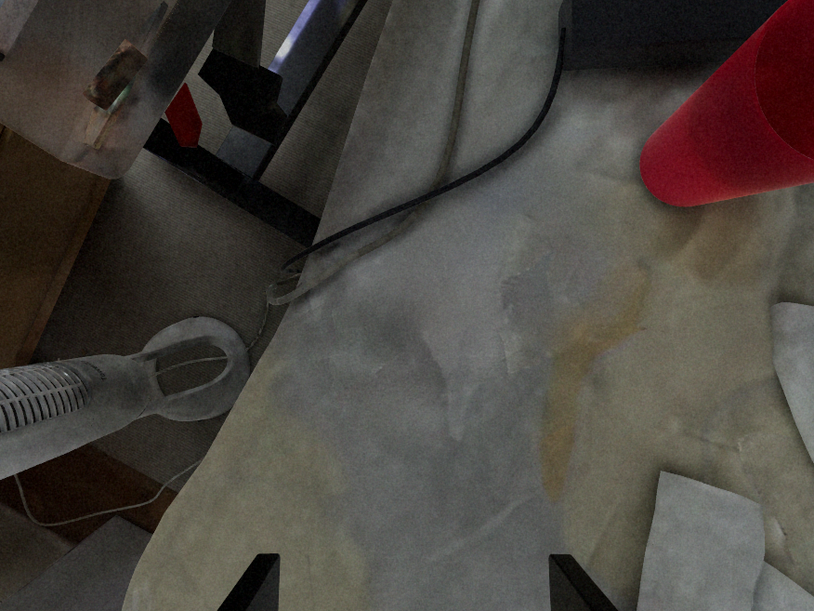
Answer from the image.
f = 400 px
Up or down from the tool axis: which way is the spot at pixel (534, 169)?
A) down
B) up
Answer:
B
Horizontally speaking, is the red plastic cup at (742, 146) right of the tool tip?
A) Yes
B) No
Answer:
A
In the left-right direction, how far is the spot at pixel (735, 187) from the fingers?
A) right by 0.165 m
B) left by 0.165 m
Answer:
A
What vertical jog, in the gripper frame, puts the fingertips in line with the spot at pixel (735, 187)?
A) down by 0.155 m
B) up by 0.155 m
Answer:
B
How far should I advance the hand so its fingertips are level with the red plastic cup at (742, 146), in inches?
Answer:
0.5 in.
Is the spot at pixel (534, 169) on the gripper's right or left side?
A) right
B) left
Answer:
A
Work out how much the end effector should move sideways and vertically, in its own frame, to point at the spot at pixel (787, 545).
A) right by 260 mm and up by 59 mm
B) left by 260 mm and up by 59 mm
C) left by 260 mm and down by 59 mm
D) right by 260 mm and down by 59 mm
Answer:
D
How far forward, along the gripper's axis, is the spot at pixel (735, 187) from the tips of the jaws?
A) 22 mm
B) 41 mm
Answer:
B
